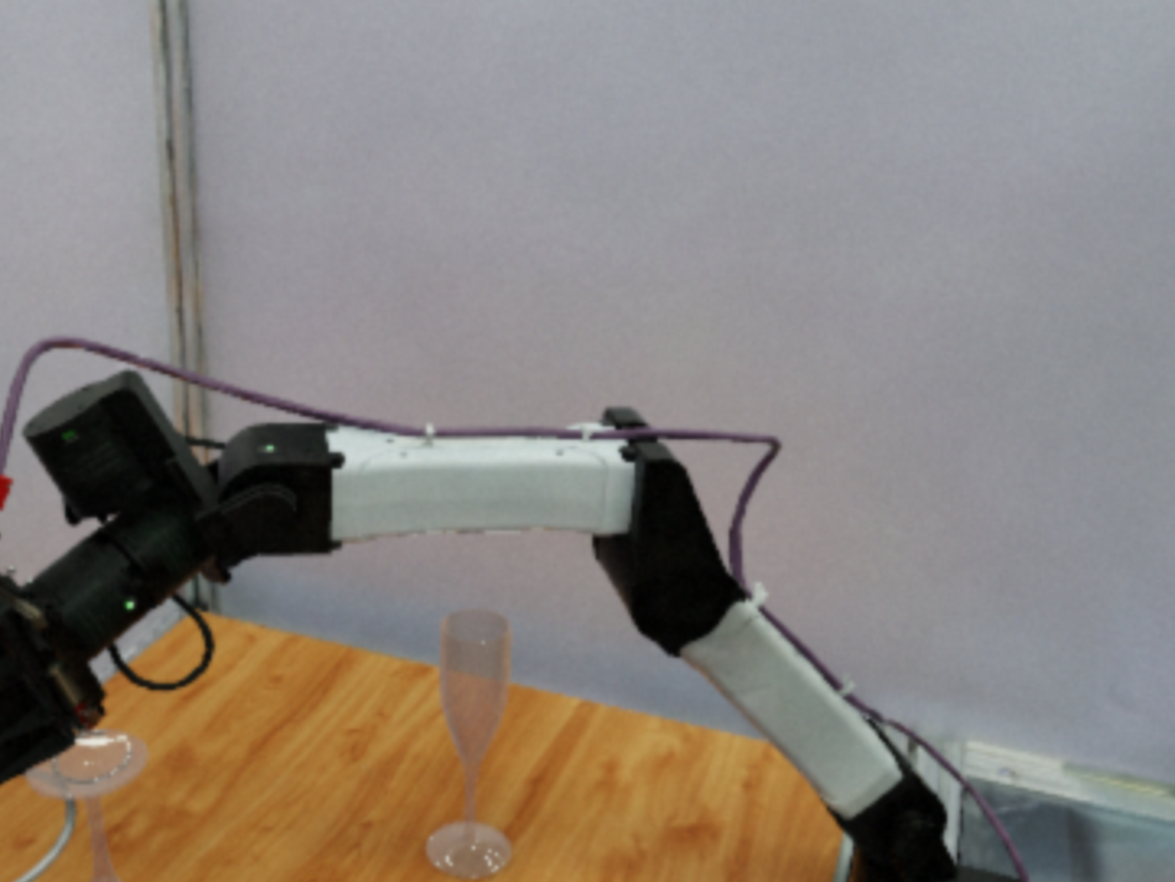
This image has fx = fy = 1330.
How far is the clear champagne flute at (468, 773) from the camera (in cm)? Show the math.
True size ≈ 21.9 cm
Edge pixels: (468, 609), (468, 877)
Apparent size = 877 - 609 = 268 px
Distance from the camera = focal length × true size / apparent size = 1330 × 21.9 / 268 = 108.7 cm
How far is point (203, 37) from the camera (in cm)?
128.4
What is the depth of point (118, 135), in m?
1.260
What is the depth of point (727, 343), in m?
1.194
